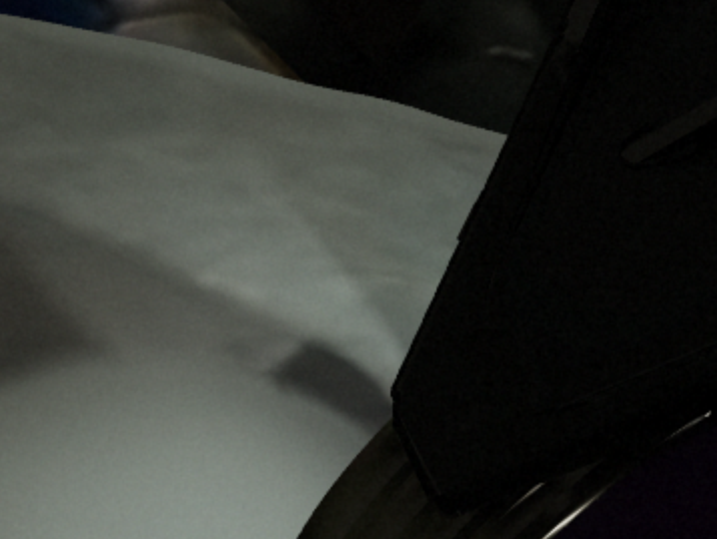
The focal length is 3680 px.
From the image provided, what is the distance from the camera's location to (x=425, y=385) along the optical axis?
0.32 meters

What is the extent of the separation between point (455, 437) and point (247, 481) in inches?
19.49

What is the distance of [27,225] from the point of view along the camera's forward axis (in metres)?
0.86

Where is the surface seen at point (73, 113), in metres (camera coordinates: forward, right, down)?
(0.883, -0.068, -0.037)

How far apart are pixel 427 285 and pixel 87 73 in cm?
10.9

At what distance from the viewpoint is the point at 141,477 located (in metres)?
0.82

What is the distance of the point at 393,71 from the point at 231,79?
322 mm

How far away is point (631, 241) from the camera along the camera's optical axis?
32.6 cm

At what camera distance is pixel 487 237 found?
1.071 ft

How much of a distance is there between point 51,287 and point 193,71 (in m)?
0.08

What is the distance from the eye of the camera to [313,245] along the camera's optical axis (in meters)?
0.85

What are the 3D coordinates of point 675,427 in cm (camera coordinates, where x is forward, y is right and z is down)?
(32.2, 2.8, 1.4)

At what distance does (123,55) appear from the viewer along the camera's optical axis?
0.90 metres

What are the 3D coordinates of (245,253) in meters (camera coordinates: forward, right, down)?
(0.851, -0.026, -0.004)

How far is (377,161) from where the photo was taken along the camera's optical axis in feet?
2.88

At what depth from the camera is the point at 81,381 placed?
829 mm

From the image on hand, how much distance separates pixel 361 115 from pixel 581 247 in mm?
569
